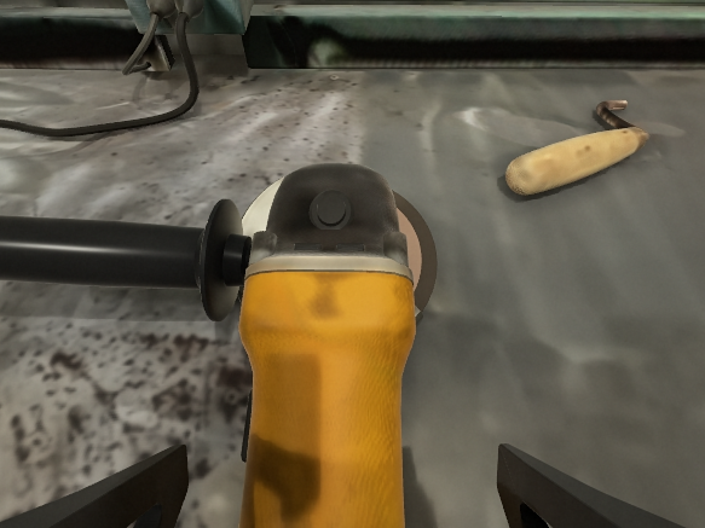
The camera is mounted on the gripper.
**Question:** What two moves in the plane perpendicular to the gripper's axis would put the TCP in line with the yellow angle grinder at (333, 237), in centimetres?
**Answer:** Left by 0.5 centimetres, up by 5.9 centimetres

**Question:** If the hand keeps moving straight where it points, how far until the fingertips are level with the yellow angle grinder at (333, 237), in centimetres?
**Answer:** 5.4 centimetres

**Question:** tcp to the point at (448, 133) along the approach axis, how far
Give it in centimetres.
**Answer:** 25.1 centimetres

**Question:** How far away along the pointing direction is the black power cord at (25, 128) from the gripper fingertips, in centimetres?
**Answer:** 23.3 centimetres

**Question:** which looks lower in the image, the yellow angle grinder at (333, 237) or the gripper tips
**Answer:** The gripper tips

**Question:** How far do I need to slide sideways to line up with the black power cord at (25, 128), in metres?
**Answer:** Left by 0.281 metres

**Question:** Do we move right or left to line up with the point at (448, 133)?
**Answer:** Right

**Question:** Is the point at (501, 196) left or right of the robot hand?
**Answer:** Right

